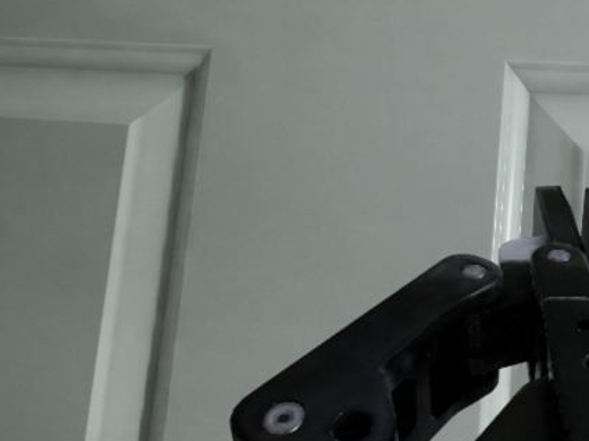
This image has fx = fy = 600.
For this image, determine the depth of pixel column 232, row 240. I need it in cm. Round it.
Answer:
It's 37 centimeters away.
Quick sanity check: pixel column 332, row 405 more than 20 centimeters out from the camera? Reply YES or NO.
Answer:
NO
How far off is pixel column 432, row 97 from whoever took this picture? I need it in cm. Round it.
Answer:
About 33 centimeters from the camera.
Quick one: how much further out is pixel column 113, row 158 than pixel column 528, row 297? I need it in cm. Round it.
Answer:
29 centimeters farther.
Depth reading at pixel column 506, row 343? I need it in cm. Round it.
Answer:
Maybe 12 centimeters.
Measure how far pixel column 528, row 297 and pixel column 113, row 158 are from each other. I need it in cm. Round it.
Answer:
Roughly 33 centimeters in a straight line.
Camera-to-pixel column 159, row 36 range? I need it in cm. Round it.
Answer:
39 centimeters, roughly.
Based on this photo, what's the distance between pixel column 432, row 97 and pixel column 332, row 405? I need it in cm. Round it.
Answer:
I'd say 27 centimeters.
